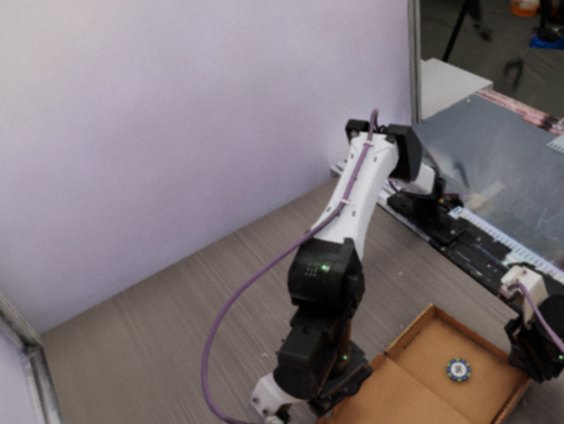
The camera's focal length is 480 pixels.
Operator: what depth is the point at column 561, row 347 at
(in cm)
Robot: Roughly 49.5 cm.
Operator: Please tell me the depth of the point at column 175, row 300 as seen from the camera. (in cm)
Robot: Roughly 104.5 cm.
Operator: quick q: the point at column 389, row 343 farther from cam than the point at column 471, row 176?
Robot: No.
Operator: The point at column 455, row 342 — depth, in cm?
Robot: Roughly 81.9 cm.
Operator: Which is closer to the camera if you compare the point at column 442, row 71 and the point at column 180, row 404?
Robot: The point at column 180, row 404.
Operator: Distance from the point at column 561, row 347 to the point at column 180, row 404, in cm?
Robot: Roughly 61.7 cm.
